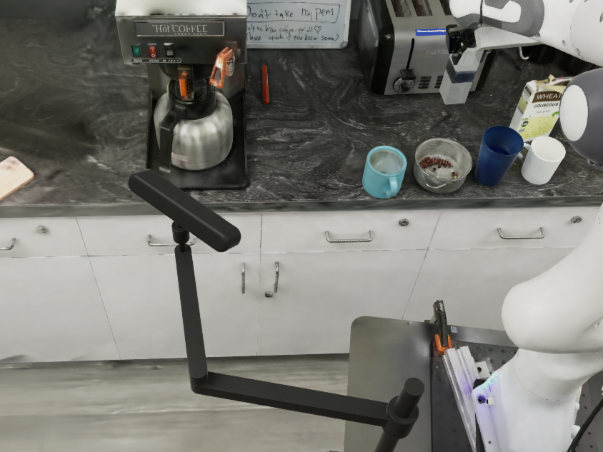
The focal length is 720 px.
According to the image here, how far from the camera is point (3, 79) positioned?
1.68 metres

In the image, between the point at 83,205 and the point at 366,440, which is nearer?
the point at 366,440

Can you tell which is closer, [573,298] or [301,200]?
[573,298]

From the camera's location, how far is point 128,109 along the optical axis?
1.65 meters

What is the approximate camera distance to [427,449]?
1357 mm

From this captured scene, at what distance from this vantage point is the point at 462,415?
137.2cm

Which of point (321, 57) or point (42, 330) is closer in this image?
point (321, 57)

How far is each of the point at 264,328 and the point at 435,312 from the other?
64.1 cm

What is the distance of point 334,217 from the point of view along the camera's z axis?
159.8 centimetres

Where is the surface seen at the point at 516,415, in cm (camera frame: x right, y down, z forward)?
(36.2, 31.8, 123.1)

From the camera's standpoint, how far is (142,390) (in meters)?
2.16

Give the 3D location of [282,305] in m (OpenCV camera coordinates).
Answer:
(-0.050, 0.211, 1.907)

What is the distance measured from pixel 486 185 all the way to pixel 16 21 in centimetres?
122.2

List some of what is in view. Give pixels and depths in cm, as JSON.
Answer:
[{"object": "silver coffee pot", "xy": [195, 131], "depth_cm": 145.6}, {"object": "turquoise mug", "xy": [384, 164], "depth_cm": 155.4}, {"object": "cupboard door", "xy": [23, 315], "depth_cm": 185.9}]

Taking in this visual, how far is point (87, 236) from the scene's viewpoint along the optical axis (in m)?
1.59

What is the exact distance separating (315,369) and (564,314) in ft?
4.33

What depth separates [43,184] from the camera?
1506 mm

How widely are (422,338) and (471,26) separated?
63.7 cm
